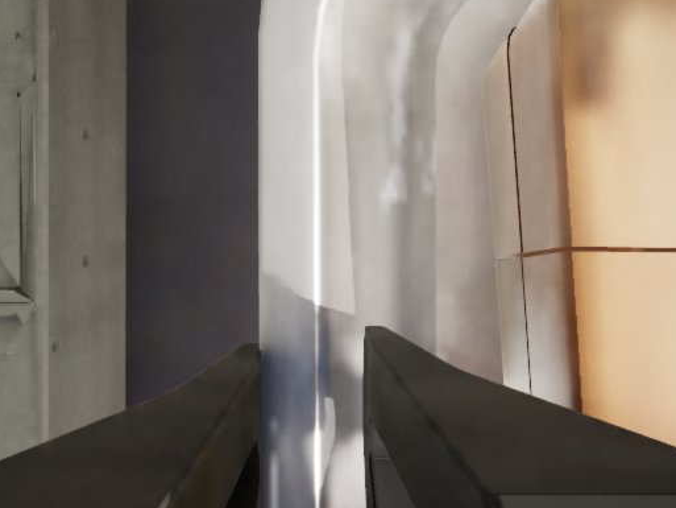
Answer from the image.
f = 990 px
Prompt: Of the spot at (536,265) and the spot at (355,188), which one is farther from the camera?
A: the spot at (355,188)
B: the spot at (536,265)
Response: A

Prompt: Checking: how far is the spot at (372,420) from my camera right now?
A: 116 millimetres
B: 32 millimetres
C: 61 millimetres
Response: A

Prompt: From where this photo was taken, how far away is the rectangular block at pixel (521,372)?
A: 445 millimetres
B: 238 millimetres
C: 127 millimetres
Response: C

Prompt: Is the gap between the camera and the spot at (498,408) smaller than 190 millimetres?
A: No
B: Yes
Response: B

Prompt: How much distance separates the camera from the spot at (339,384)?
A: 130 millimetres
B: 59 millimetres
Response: A

